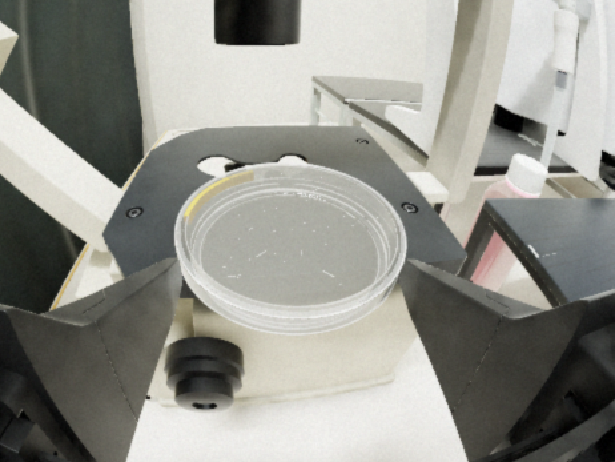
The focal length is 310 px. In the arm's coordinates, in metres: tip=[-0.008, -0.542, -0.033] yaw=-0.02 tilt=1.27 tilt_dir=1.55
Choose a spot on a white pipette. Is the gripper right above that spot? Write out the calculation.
White pipette: at (565, 40)
Going straight down, the gripper lands at: (289, 293)
Gap right in the picture ≈ 0.273 m
Gap up in the picture ≈ 0.160 m
Picture right, in the arm's axes = (cos(yaw), sin(yaw)) = (cos(-0.02), sin(-0.02)) = (1.000, -0.020)
Picture up, in the arm's axes = (-sin(yaw), cos(yaw)) = (0.020, 1.000)
Move = gap right × picture right + gap up × picture up = 0.273 × (1.000, -0.020) + 0.160 × (0.020, 1.000) = (0.276, 0.155) m
Target = tip + move = (-0.008, -0.542) + (0.276, 0.155) = (0.268, -0.387) m
Length of the move = √(0.276² + 0.155²) = 0.317 m
Lined up (within 0.02 m)? 0.317 ≥ 0.02, so no
